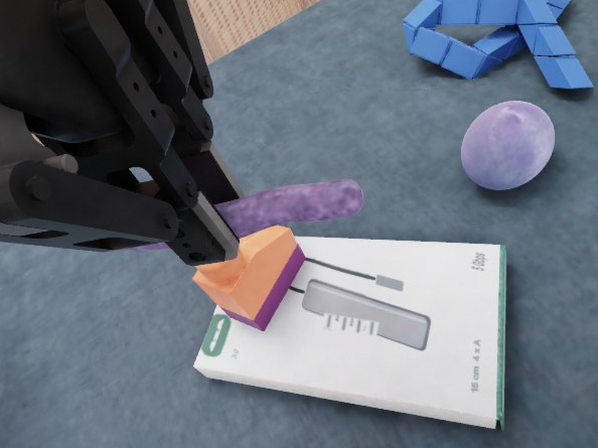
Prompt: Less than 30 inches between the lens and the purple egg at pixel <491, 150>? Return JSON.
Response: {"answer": true}

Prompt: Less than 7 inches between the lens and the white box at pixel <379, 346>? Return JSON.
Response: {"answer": false}

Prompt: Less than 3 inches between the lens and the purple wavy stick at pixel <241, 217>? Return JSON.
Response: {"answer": false}

